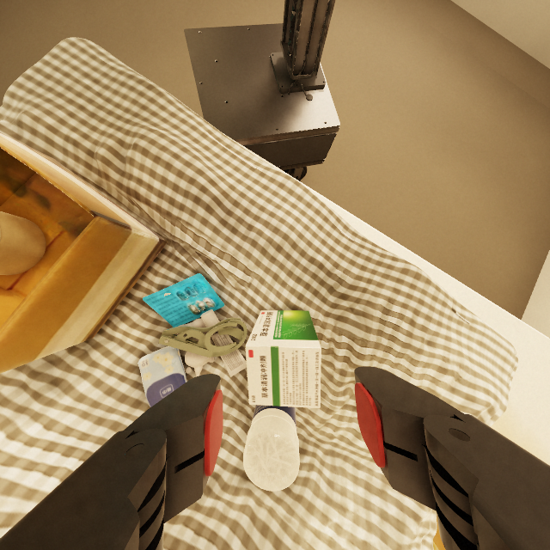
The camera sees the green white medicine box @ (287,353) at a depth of 150 mm.
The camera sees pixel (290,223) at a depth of 227 mm.
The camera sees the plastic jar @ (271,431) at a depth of 175 mm.
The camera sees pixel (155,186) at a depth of 217 mm.
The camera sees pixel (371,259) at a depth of 247 mm.
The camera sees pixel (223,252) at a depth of 228 mm.
